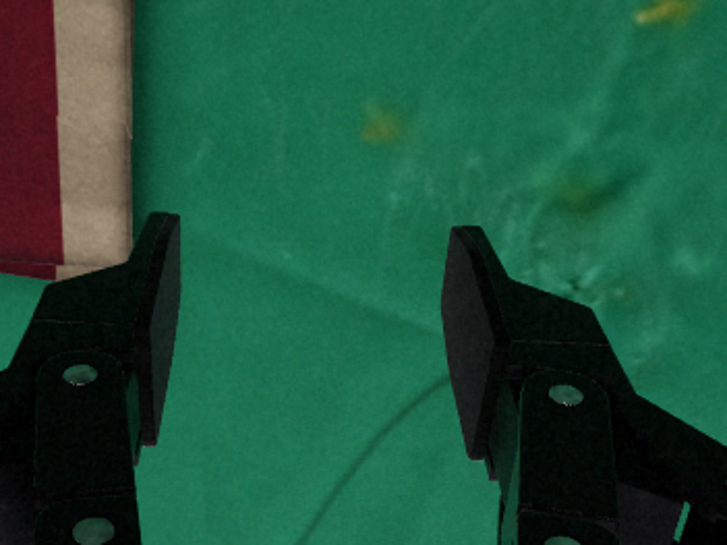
Prompt: I need to know if point [291, 137] is closer than 50cm to the camera. Reply YES or NO.
Response: YES.

Prompt: Tell me the distance between the camera and point [90, 467]. Roughly is fine. Reply in plain English.
Response: The distance between the camera and point [90, 467] comes out to 11cm.

Prompt: Say the depth of point [251, 166]. Roughly is fine. Reply in plain English.
Response: The distance from the camera to point [251, 166] is 32cm.

Prompt: Quick one: point [243, 305] nearer the lens than point [578, 5]? Reply YES or NO.
Response: NO.

Prompt: For this image, is point [361, 444] less than 10cm away from the camera? Reply YES or NO.
Response: NO.

Prompt: Let me know the depth of point [388, 141]. Roughly is fine. Reply in plain English.
Response: The distance between the lens and point [388, 141] is 31cm.

Prompt: How far is point [90, 467] away from point [361, 444]? Roughly is fine. Reply in plain English.
Response: The distance separating point [90, 467] and point [361, 444] is roughly 24cm.

